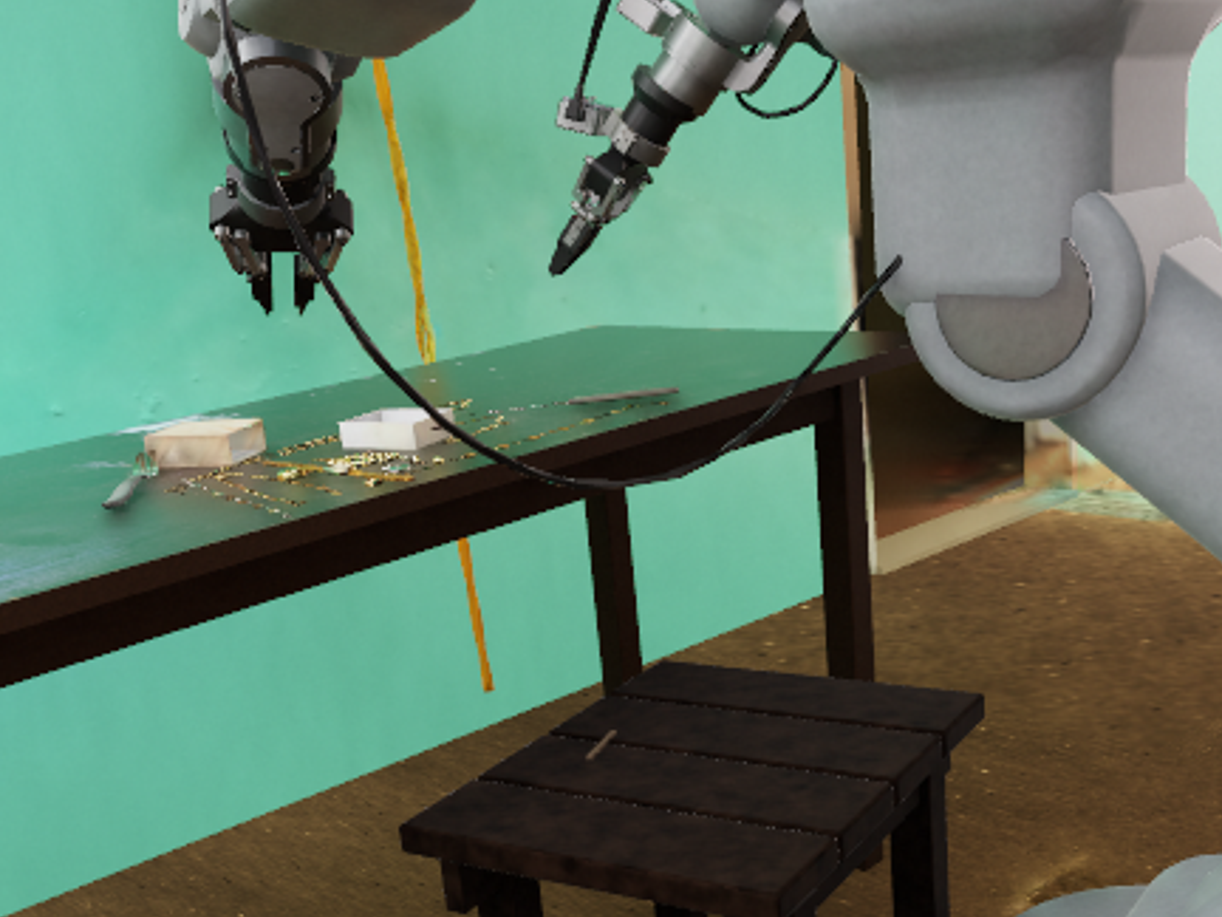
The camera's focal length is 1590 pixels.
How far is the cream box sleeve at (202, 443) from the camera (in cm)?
147.2
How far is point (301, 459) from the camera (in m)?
1.440
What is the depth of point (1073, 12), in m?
0.860
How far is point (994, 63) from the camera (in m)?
0.912
